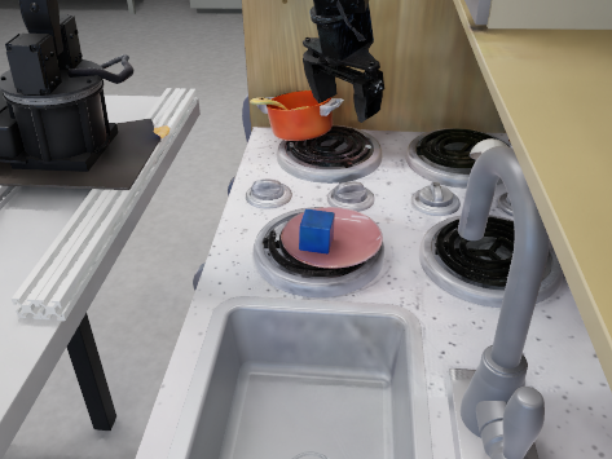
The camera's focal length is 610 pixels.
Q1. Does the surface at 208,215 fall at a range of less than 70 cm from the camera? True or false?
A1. false

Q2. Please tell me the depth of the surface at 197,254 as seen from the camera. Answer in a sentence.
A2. It's 160.2 cm away.

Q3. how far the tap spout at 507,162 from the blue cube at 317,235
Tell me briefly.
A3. roughly 24.2 cm

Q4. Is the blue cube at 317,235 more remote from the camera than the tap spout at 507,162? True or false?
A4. true

